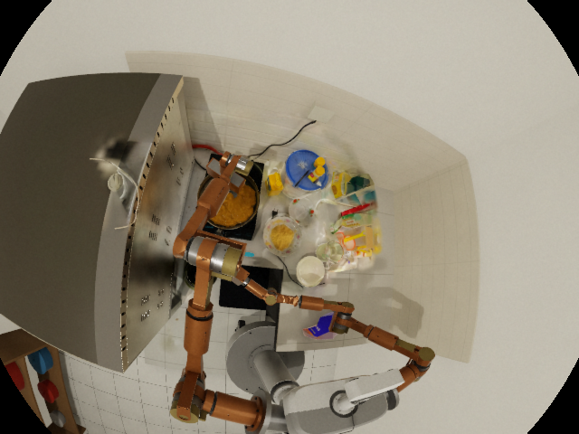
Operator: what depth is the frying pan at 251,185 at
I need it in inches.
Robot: The distance from the camera to the frying pan at 251,185 is 38.4 inches.
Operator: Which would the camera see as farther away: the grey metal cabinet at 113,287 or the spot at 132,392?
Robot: Between the grey metal cabinet at 113,287 and the spot at 132,392, the object deeper in the scene is the spot at 132,392.
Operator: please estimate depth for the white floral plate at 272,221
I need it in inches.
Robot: Looking through the camera, the white floral plate at 272,221 is about 43.8 inches away.
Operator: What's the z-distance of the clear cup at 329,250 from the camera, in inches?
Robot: The distance from the camera to the clear cup at 329,250 is 47.2 inches.
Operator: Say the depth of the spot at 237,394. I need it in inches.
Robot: The z-distance from the camera to the spot at 237,394 is 55.3 inches.
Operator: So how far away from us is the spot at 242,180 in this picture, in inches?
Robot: Seen from the camera, the spot at 242,180 lies at a depth of 31.5 inches.
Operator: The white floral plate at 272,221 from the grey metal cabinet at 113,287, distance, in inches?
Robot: The distance of the white floral plate at 272,221 from the grey metal cabinet at 113,287 is about 32.3 inches.
